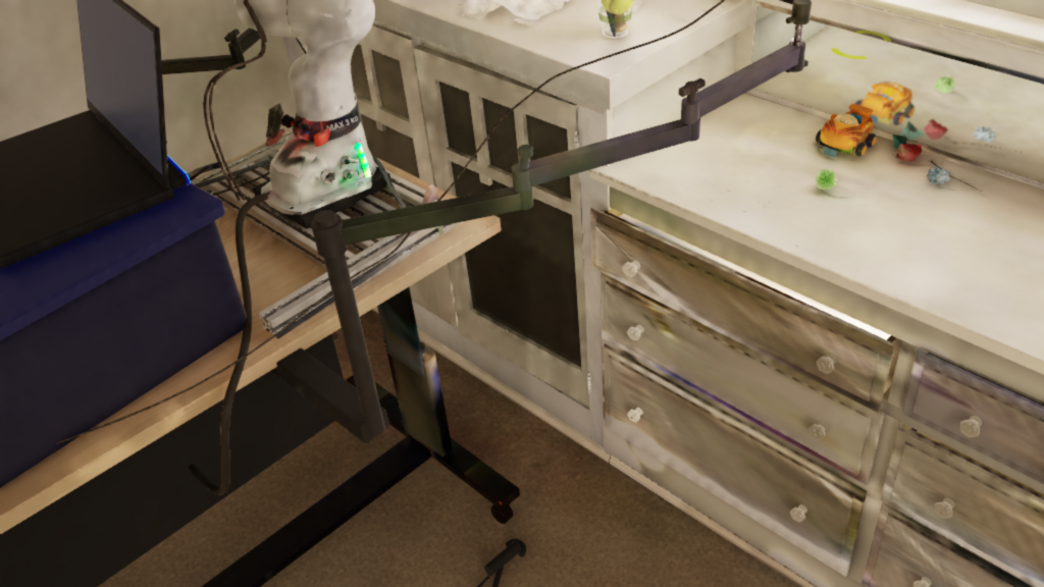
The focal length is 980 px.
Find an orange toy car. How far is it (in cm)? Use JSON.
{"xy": [834, 137], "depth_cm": 189.0}
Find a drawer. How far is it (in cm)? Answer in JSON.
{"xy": [692, 424], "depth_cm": 214.6}
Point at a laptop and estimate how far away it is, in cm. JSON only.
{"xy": [104, 158], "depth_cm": 158.4}
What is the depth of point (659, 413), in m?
2.21
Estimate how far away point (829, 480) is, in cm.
192.4
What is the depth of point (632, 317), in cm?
210.6
